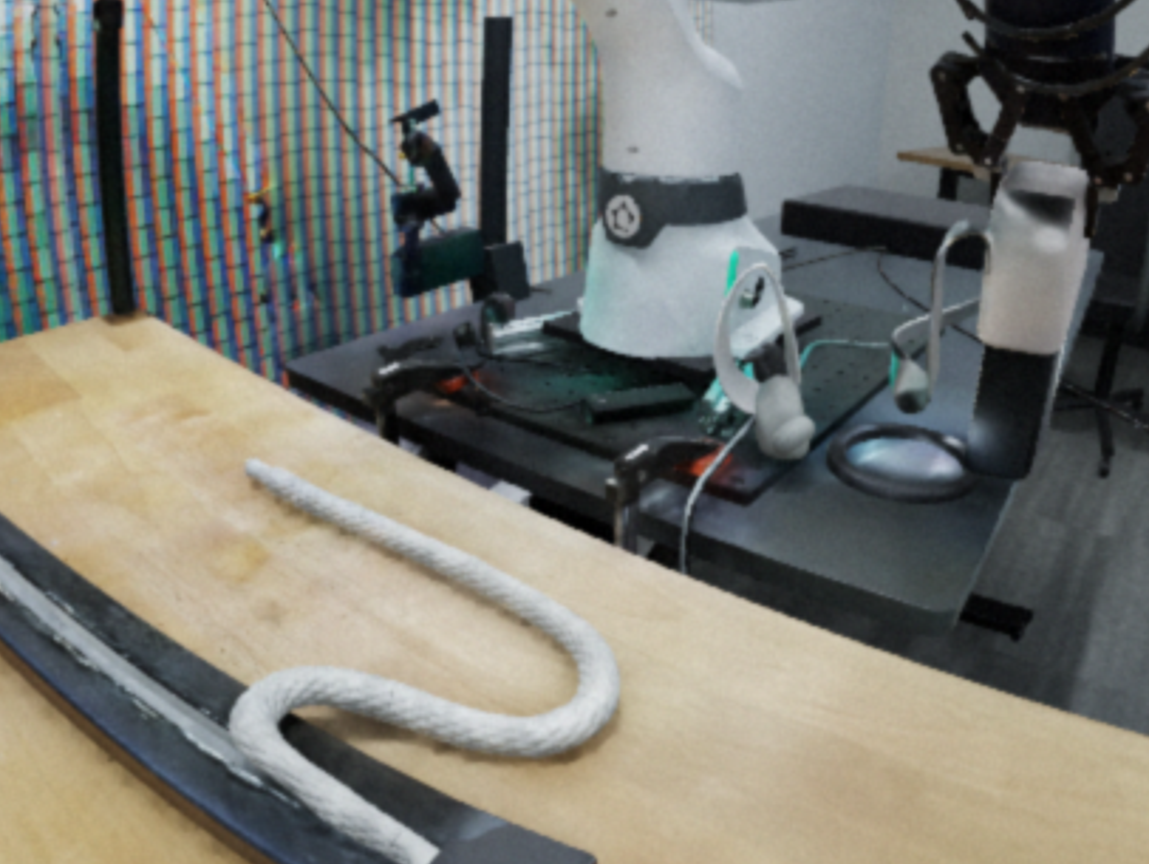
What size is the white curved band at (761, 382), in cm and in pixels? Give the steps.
Real size ≈ 12.2 cm
Endpoints: (740, 277), (777, 458)
Apparent size = √((777 - 740)² + (458 - 277)²) = 185 px
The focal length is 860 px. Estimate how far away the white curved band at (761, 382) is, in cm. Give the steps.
Distance = focal length × real size / apparent size = 860 × 12.2 / 185 = 56.7 cm
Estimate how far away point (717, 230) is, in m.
0.67
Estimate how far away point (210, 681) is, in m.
0.33
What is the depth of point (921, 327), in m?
0.63
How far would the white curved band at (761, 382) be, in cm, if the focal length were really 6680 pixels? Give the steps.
Distance = focal length × real size / apparent size = 6680 × 12.2 / 185 = 440.5 cm
